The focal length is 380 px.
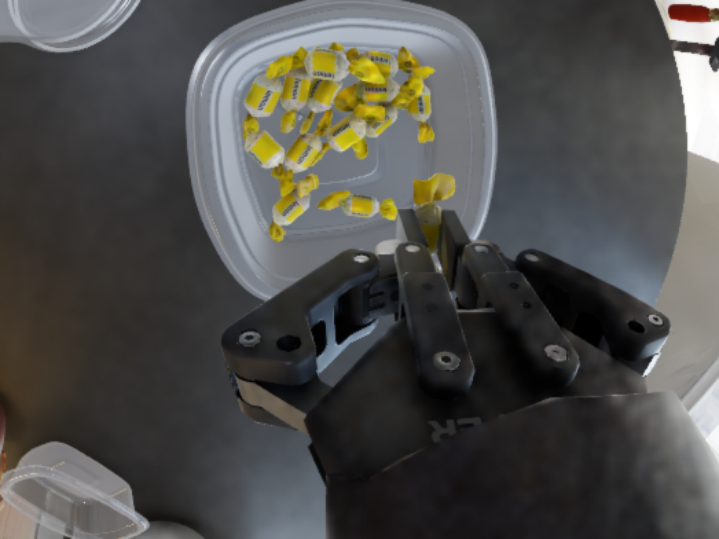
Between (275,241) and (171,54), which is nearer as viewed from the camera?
(171,54)

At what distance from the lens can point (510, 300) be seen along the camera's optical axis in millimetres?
93

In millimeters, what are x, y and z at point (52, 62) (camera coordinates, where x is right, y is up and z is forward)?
(-194, 127, 159)

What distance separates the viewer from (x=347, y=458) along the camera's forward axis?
0.205 ft

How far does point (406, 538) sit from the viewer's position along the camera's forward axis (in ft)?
0.122

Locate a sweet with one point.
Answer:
(429,223)

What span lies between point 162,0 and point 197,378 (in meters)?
0.293

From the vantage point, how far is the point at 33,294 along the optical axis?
226 mm

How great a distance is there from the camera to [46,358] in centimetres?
25.4

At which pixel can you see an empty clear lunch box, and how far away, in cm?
[110, 516], 34.8 cm

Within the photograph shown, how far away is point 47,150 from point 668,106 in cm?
58.4

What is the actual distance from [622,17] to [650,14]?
0.056 m

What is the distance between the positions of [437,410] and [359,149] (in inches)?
7.64

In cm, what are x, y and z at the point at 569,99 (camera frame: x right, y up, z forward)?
(18.1, 14.6, 27.1)

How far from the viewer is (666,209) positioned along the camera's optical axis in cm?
38.7

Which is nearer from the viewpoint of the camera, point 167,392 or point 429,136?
point 429,136

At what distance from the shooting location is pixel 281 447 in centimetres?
38.6

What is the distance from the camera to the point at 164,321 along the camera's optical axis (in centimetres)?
27.2

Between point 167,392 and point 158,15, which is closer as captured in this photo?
point 158,15

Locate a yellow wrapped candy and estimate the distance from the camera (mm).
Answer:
(421,107), 228 mm
